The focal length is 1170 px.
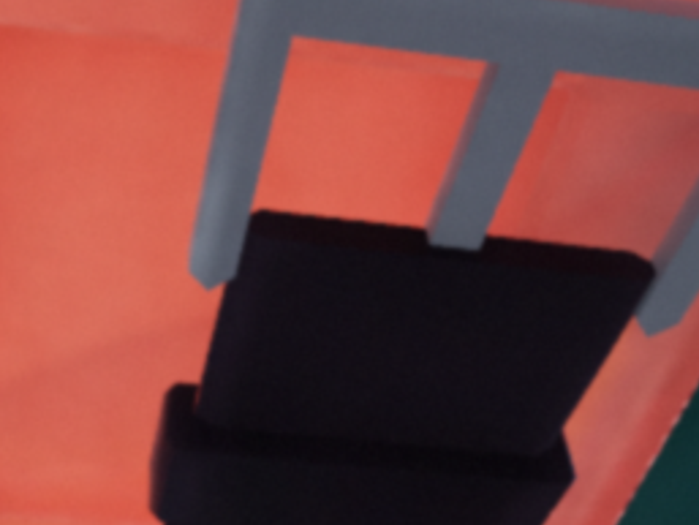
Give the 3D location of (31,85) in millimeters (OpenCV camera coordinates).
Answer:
(-26, -14, 94)

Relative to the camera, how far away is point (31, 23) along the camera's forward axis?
0.079 meters

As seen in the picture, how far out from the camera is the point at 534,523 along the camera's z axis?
7.5cm

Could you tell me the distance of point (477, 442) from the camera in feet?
0.233

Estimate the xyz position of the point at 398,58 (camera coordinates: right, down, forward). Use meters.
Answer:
(0.003, -0.014, 0.085)

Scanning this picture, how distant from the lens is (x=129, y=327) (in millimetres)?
111

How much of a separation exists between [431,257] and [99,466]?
0.071m

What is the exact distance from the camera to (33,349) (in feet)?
0.362

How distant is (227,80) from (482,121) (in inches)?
0.48

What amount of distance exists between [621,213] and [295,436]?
3.8 cm

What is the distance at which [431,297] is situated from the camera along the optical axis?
0.204ft

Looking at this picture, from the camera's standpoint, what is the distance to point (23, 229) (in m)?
0.102

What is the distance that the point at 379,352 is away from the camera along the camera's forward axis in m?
0.065

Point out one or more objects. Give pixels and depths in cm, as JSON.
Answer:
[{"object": "black watch", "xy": [393, 374], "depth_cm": 6.6}]

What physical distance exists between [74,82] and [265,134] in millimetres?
45
